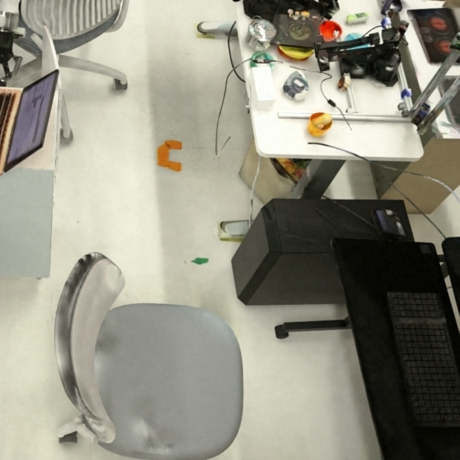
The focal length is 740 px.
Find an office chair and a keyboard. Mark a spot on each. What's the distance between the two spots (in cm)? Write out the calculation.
Office chair: at (194, 374), depth ≈ 226.1 cm
Keyboard: at (426, 369), depth ≈ 208.7 cm
Offset across the image ≈ 65.0 cm
Depth offset = 226.1 − 208.7 = 17.4 cm
Straight-line distance = √(offset across the image² + depth offset²) = √(65.0² + 17.4²) = 67.3 cm
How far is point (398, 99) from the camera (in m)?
2.642
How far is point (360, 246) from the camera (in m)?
2.276
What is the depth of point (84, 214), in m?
2.978
